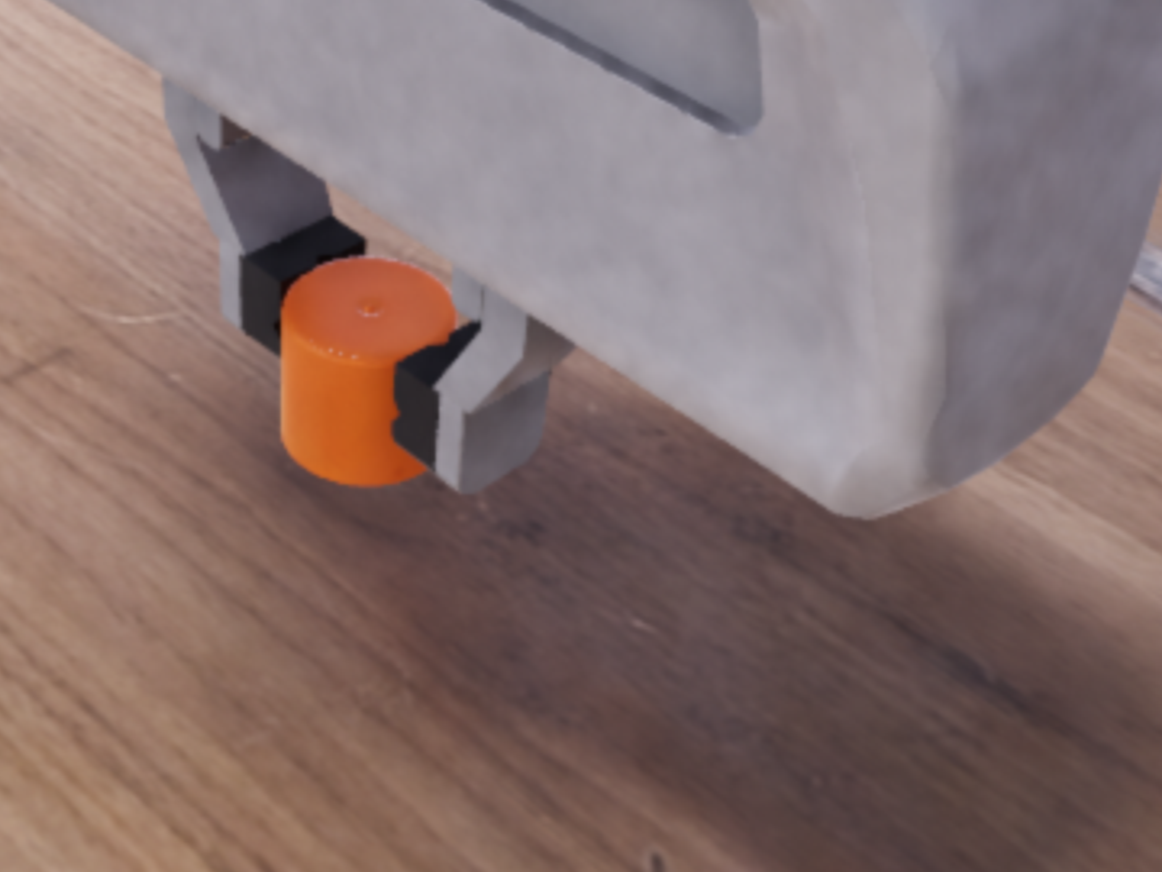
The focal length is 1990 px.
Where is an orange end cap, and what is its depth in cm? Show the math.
Location: (337, 434)
Edges: (369, 259), (369, 484)
Size in pixels = 484 - 259 = 225 px
Physical size ~ 3.4 cm
Distance from the camera = focal length * physical size / size in pixels = 1990 * 3.4 / 225 = 30.1 cm
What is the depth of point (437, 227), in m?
0.248
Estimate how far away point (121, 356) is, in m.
0.375
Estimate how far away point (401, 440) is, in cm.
29.3
